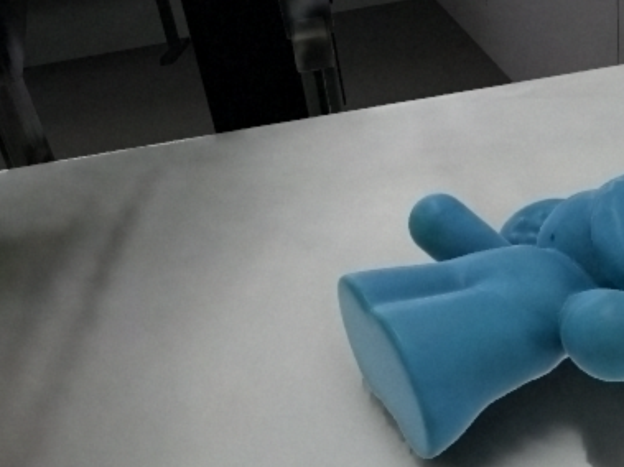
camera to the spot at pixel (117,349) longer than camera to the blue toy @ (591,305)?
[A] Yes
[B] No
Answer: [A] Yes
camera to the spot at pixel (572,96) longer than camera to the spot at pixel (560,321)?
[A] No
[B] Yes
Answer: [B] Yes
camera to the spot at pixel (595,364) longer than camera to the spot at pixel (262,321)?
[A] No
[B] Yes
Answer: [A] No
If you measured straight from the spot at pixel (153,423) to the spot at pixel (117,349) with a ruler, what would you get?
[A] 7 cm
[B] 4 cm
[C] 12 cm
[D] 21 cm
Answer: [B] 4 cm
Find the distance between the spot at pixel (153,423) and the camera.
[A] 67 cm
[B] 17 cm
[C] 34 cm
Answer: [B] 17 cm
